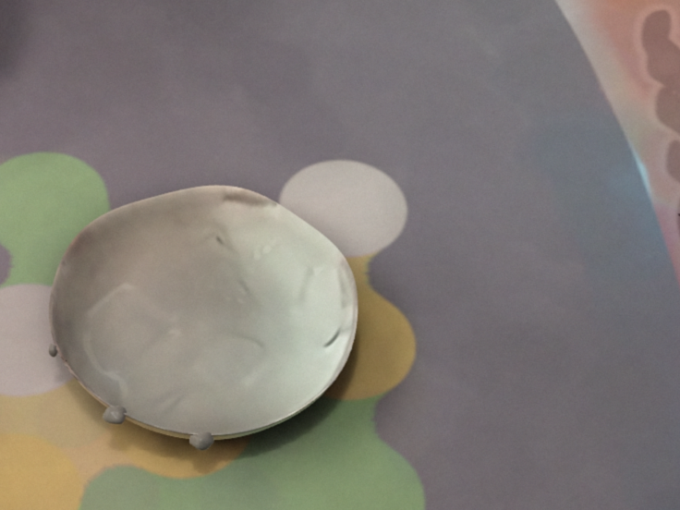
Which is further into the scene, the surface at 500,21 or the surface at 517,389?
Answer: the surface at 500,21
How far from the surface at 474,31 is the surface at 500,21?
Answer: 2 cm
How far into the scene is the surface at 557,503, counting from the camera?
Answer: 74 cm
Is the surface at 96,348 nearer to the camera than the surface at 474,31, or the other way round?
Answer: the surface at 96,348
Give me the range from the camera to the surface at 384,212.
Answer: 85 cm
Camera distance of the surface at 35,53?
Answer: 91 cm
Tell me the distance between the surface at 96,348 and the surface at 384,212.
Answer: 18 cm
